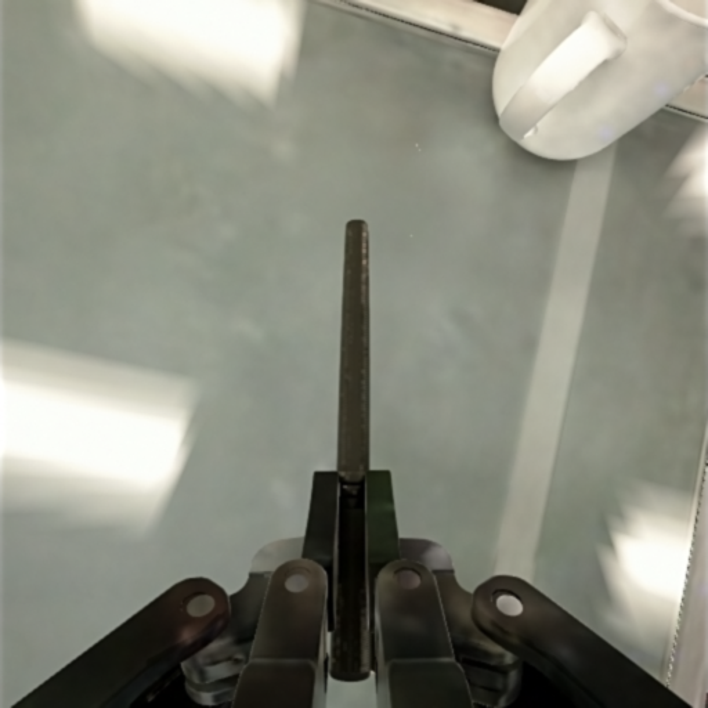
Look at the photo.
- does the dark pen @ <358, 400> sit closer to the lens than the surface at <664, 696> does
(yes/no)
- No.
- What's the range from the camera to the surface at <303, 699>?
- The surface at <303, 699> lies at roughly 75 millimeters from the camera.
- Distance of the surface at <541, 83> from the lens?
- In camera coordinates, the surface at <541, 83> has a depth of 194 millimeters.
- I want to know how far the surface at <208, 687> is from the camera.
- The surface at <208, 687> sits 97 millimeters from the camera.
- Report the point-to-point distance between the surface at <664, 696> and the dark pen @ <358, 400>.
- The distance separating the surface at <664, 696> and the dark pen @ <358, 400> is roughly 92 millimeters.
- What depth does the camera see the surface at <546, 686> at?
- In this image, the depth of the surface at <546, 686> is roughly 96 millimeters.
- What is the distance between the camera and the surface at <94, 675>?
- The estimated depth of the surface at <94, 675> from the camera is 82 millimeters.
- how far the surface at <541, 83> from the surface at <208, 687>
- distance from the surface at <541, 83> to the surface at <208, 687> is roughly 219 millimeters
